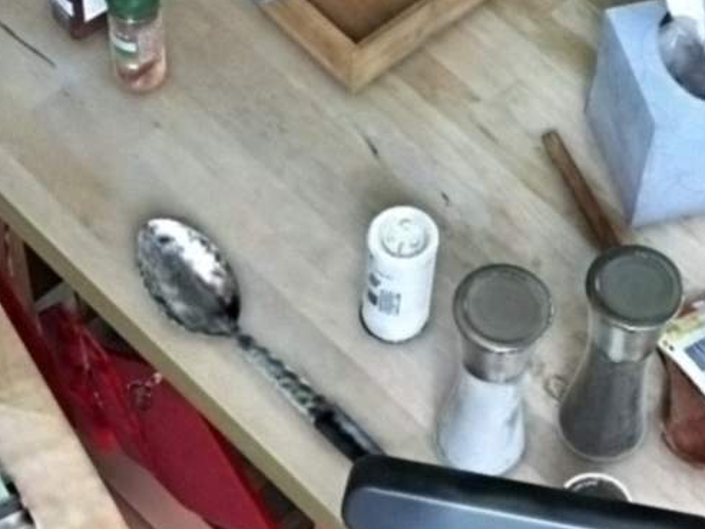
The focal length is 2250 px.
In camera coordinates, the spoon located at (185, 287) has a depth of 1.64 m.
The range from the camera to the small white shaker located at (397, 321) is 1.61 m.
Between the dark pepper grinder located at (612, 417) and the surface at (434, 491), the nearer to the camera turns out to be the surface at (434, 491).
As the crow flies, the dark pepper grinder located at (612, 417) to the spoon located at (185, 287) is 0.33 m.
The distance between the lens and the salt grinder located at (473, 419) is 1.52 m.
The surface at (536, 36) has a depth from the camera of 1.78 m.
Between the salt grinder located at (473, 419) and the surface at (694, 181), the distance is 0.27 m.
